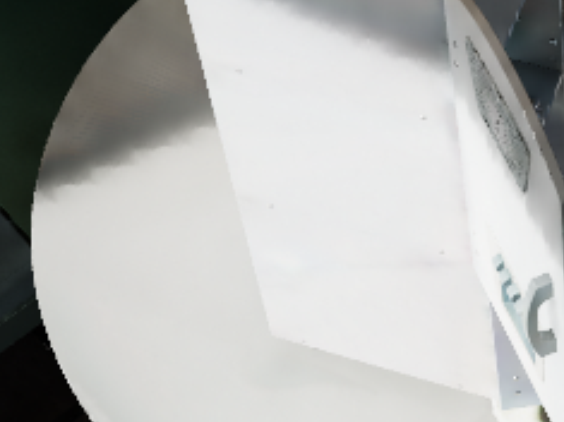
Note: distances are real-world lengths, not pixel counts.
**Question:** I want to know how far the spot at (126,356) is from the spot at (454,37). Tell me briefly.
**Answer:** Looks like 0.90 meters.

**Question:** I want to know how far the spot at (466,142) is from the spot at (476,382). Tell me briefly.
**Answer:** Looks like 0.52 meters.

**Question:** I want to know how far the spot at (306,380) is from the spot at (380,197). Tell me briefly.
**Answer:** Looks like 0.45 meters.

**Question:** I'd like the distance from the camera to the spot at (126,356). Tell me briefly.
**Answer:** Roughly 3.04 meters.

